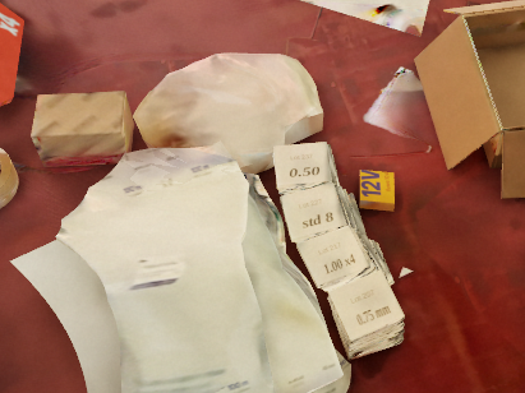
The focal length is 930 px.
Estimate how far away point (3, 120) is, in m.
1.74
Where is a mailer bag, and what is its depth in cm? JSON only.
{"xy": [159, 212], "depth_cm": 142.2}
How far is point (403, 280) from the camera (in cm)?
151.6
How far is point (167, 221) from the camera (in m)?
1.40
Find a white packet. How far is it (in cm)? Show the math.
Location: (334, 266)
Edges: (306, 266), (360, 246)
Apparent size = sqrt((360 - 306)**2 + (266 - 246)**2) = 58 px
Physical size ~ 8.9 cm
Depth = focal length * physical size / apparent size = 930 * 8.9 / 58 = 142.7 cm
